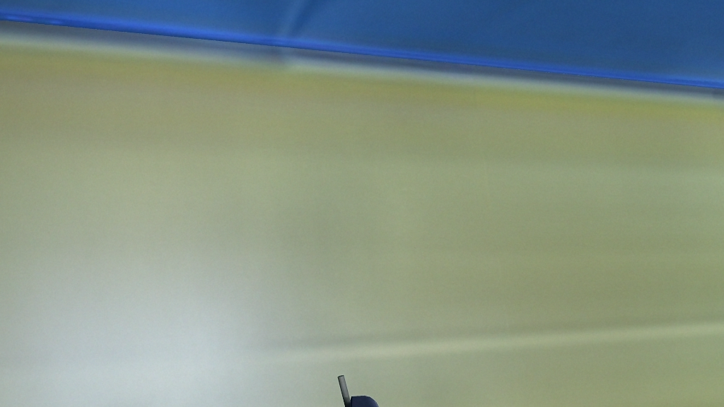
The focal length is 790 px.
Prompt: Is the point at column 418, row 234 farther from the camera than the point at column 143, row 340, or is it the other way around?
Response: The point at column 418, row 234.

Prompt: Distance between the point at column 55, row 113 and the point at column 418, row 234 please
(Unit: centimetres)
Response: 11.2 cm.

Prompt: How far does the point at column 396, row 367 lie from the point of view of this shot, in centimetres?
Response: 23.2 cm.

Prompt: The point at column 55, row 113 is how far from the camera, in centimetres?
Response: 21.3 cm.

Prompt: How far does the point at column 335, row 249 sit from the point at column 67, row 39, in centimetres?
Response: 9.6 cm.

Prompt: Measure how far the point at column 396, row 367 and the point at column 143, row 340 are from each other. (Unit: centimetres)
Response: 7.3 cm.

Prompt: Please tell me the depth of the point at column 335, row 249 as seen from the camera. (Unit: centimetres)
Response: 23.4 cm.

